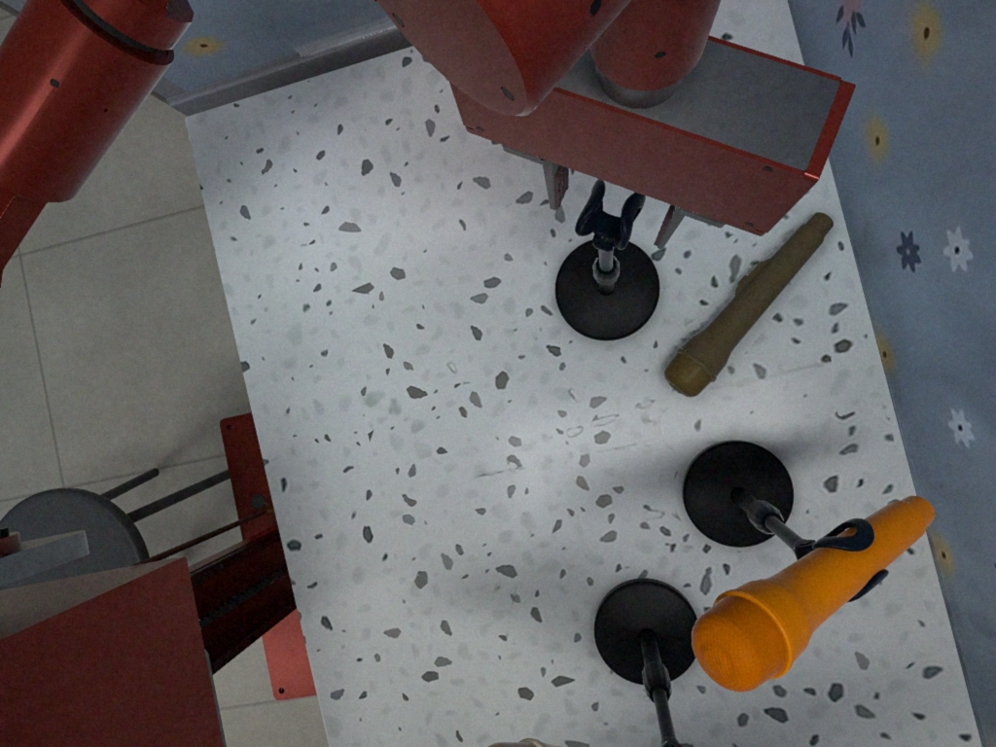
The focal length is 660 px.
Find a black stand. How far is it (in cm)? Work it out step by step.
Position in the image: (588, 285)
Endpoints: (572, 250), (659, 281)
Size in pixels = sqrt((659 - 572)^2 + (281 - 250)^2) = 92 px
Real size ≈ 9.9 cm
Distance from the camera = focal length * real size / size in pixels = 660 * 9.9 / 92 = 71.0 cm
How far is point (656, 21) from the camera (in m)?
0.205
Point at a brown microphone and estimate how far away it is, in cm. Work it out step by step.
Position in the image: (732, 322)
Endpoints: (676, 391), (813, 215)
Size in pixels = sqrt((813 - 676)^2 + (391 - 215)^2) = 223 px
Real size ≈ 23.3 cm
Distance from the camera = focal length * real size / size in pixels = 660 * 23.3 / 223 = 69.0 cm
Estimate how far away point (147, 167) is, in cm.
162.6
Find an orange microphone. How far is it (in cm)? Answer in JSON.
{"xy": [741, 627], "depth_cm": 35.1}
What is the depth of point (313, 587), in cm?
78.6
